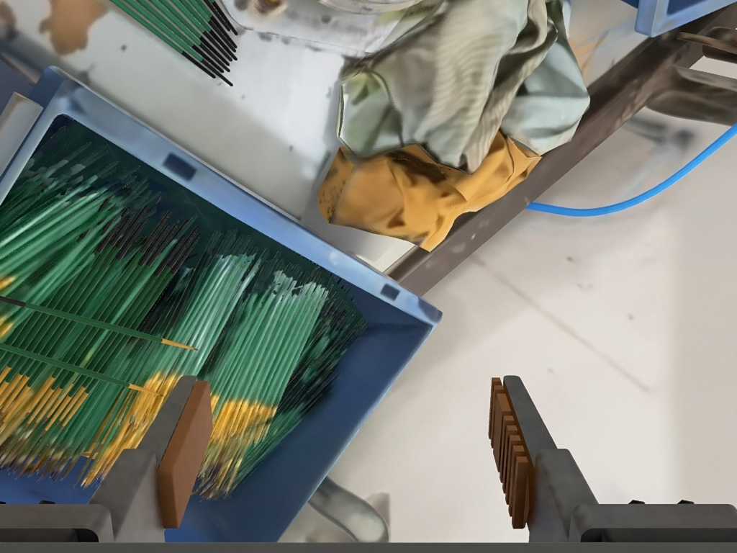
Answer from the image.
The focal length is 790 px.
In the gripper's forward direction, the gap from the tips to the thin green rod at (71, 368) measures 30.3 cm.
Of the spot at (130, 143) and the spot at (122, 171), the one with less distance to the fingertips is the spot at (130, 143).
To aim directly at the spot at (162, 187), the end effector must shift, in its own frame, down.
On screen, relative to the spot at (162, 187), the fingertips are lower.
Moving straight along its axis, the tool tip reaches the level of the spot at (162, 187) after 34.7 cm.
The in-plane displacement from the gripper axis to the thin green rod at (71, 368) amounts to 19.4 cm to the left and 14.4 cm down.
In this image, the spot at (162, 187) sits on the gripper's left.
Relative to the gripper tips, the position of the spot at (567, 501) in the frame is lower.
